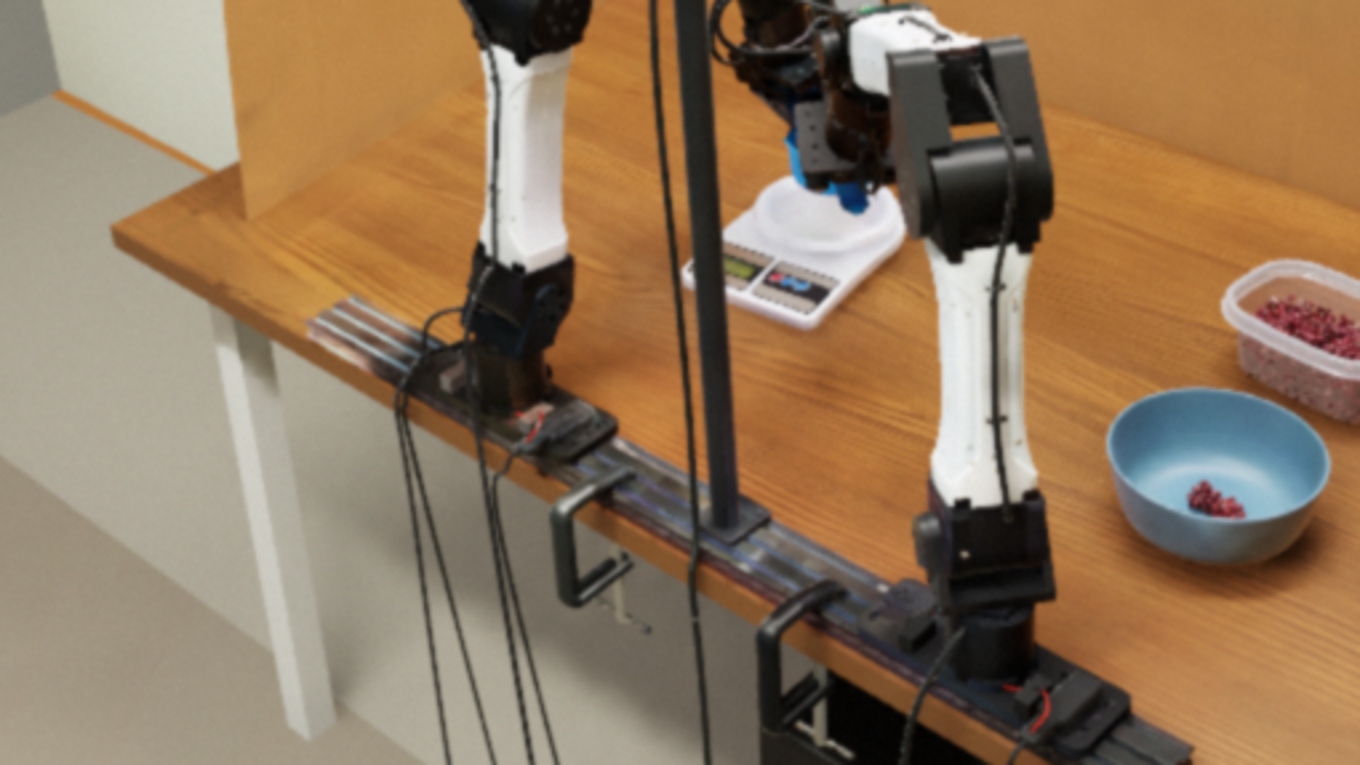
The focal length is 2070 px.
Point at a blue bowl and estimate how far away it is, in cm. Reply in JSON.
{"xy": [1217, 449], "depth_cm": 170.2}
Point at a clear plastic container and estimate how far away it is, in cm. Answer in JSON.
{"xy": [1249, 289], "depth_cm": 181.5}
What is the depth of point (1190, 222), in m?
2.035
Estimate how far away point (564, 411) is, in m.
1.769
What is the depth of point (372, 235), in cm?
212.7
